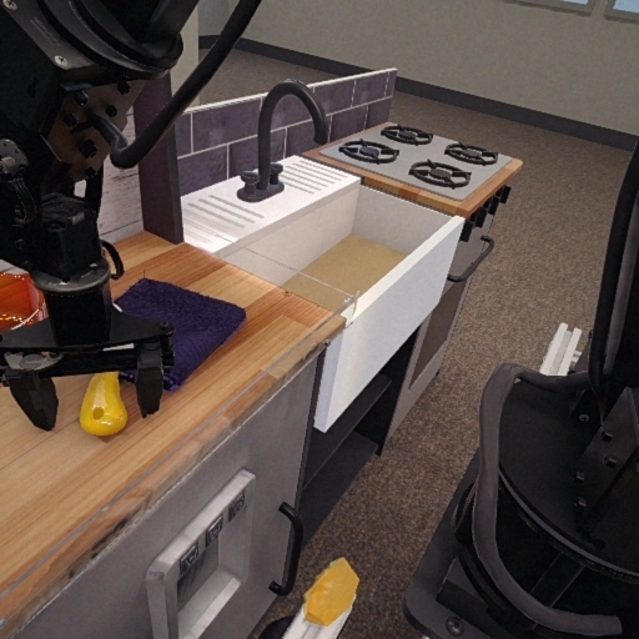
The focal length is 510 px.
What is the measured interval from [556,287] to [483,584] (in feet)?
5.252

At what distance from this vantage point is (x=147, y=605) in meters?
0.385

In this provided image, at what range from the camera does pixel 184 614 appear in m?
0.491

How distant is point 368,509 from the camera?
0.902 m

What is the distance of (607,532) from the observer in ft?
0.549

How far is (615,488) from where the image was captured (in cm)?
16.2

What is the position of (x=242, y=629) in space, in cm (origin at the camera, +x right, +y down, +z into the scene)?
(-9.9, 39.8, 64.9)

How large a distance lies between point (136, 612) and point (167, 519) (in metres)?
0.082

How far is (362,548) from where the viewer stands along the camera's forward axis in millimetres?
841

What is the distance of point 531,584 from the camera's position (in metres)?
0.210

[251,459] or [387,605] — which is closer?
[251,459]

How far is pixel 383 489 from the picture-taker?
0.940m

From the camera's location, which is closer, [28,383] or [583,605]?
[583,605]

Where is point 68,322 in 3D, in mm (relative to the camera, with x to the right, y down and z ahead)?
(-137, 2, 275)

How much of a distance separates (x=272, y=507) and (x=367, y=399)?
331mm

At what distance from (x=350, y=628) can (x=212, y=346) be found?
1.877 feet

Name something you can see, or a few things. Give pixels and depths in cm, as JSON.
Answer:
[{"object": "knife", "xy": [100, 419], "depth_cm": 30.9}]

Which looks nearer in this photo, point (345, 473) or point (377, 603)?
point (377, 603)
